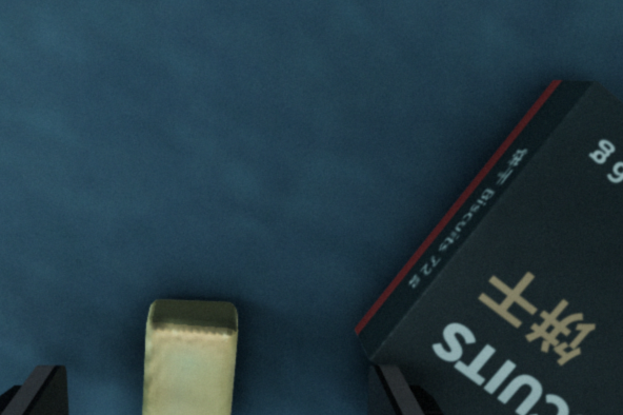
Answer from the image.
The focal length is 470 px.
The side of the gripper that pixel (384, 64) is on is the right.
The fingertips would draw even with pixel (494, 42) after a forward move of 11 millimeters.
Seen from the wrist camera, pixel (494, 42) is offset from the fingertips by 80 millimeters right.
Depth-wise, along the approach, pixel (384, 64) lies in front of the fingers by 11 millimeters.
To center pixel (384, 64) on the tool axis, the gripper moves 48 millimeters right and 93 millimeters up.
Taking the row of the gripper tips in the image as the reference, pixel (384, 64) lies above it.
